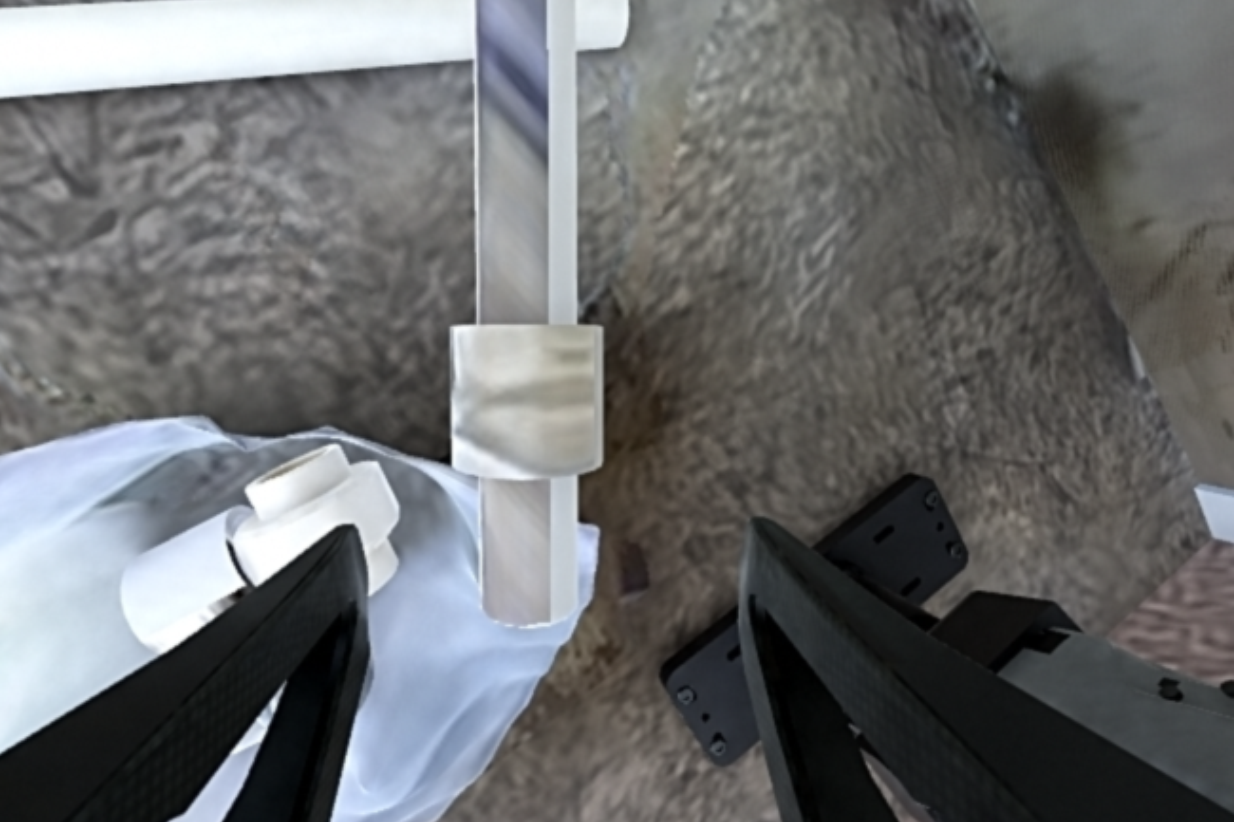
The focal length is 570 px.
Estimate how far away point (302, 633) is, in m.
0.075
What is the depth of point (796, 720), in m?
0.081
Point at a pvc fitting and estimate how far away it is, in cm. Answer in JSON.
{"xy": [507, 422], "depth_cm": 13.3}
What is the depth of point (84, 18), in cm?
21.4
